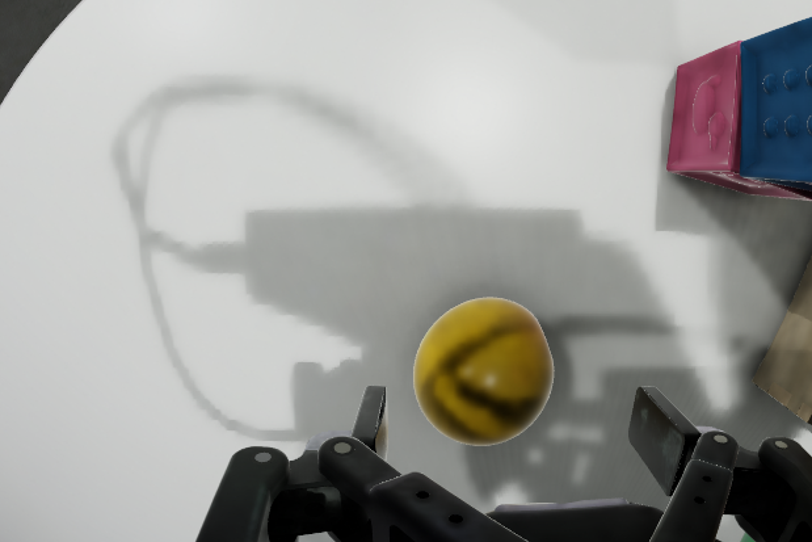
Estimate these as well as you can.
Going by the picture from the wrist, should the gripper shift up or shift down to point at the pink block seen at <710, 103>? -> up
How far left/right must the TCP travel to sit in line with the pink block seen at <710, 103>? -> 8.8 centimeters right
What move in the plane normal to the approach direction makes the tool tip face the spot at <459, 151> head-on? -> 1.6 centimeters left; 8.7 centimeters up
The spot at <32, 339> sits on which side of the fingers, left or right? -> left
